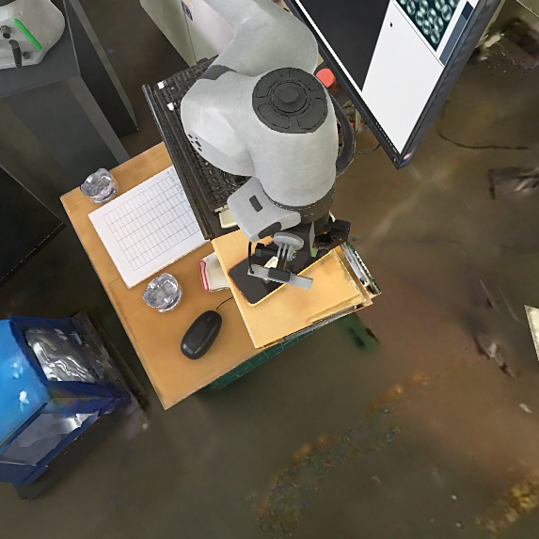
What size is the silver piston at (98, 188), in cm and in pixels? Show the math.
Real span ≈ 7.9 cm
Opposite edges: (88, 200), (112, 175)
Span in the image = sqrt((112 - 88)^2 + (200 - 175)^2) = 35 px
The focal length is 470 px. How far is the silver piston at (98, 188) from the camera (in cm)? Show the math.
Distance = focal length * real span / span in the image = 470 * 7.9 / 35 = 106.1 cm
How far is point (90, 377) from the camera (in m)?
1.415
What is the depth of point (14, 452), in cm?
120.2
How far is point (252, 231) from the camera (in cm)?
55.4
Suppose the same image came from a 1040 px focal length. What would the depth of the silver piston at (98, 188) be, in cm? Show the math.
Distance = focal length * real span / span in the image = 1040 * 7.9 / 35 = 234.7 cm
